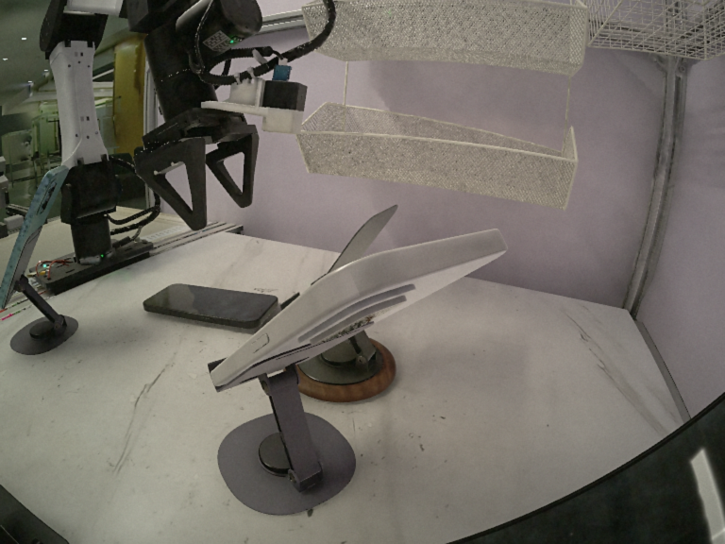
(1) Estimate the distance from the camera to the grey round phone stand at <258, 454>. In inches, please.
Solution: It's about 8.2 inches away.
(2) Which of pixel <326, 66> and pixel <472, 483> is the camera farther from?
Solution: Pixel <326, 66> is the more distant one.
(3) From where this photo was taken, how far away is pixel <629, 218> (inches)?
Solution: That's 17.3 inches.
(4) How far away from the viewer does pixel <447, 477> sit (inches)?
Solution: Pixel <447, 477> sits about 7.9 inches away.
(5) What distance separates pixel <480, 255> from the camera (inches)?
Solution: Close to 3.9 inches.
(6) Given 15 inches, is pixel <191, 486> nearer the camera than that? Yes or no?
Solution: Yes
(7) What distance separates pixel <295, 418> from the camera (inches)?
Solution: Looks like 7.3 inches.
